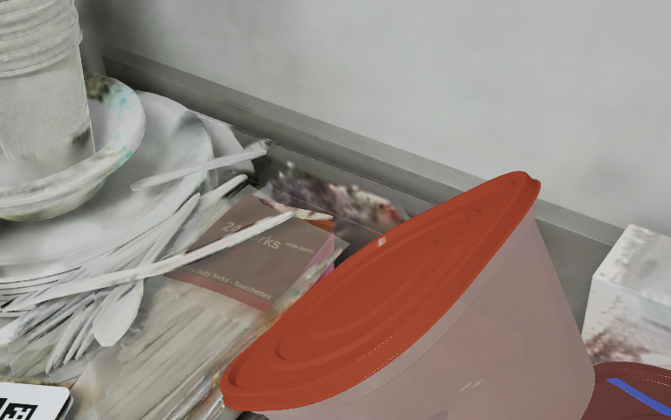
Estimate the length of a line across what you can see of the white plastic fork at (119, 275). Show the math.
Real size ≈ 15.4 cm
Edge pixels: (3, 312), (272, 227)
Apparent size = √((272 − 3)² + (312 − 227)²) = 282 px
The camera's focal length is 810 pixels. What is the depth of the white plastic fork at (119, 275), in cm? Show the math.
Distance from the camera = focal length × real size ÷ apparent size = 810 × 15.4 ÷ 282 = 44.2 cm
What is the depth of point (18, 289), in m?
0.50
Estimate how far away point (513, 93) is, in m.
0.47
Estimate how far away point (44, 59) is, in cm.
49.6
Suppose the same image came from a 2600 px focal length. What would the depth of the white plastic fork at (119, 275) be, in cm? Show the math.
Distance from the camera = focal length × real size ÷ apparent size = 2600 × 15.4 ÷ 282 = 142.0 cm
